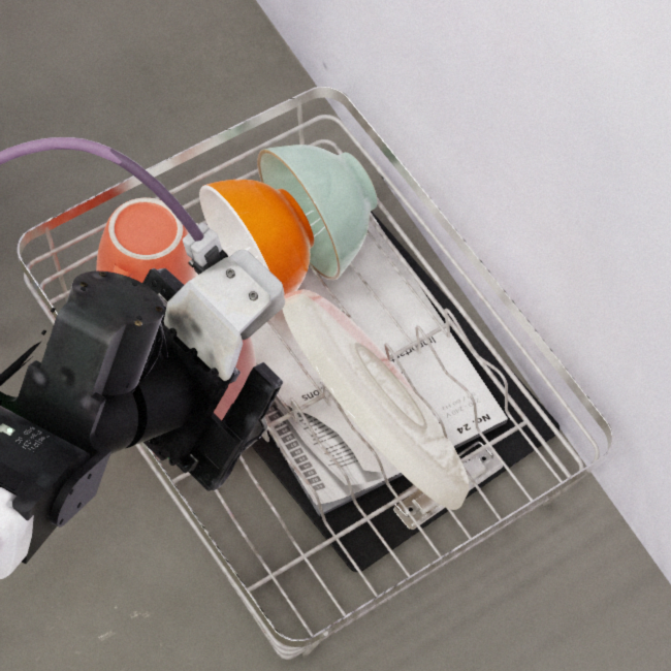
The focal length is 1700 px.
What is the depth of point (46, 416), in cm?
101.5
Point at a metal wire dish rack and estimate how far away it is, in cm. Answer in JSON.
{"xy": [291, 646], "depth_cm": 121.3}
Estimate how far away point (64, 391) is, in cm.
100.4
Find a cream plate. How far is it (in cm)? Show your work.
Location: (390, 395)
Edges: (293, 292), (462, 503)
Apparent span = √((462 − 293)² + (503 − 292)²) = 270 px
True span ≈ 20.1 cm
Distance from the camera = focal length × true span / apparent span = 1700 × 20.1 / 270 = 126.6 cm
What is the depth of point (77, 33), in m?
1.567
